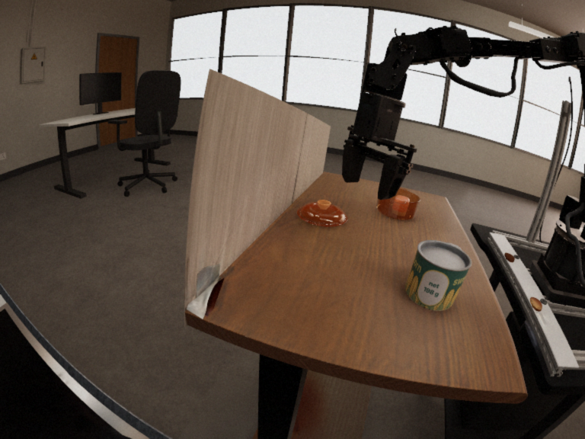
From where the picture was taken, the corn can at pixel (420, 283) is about 282 millimetres away.
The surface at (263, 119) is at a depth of 331 millimetres.
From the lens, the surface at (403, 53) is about 252 millimetres away.
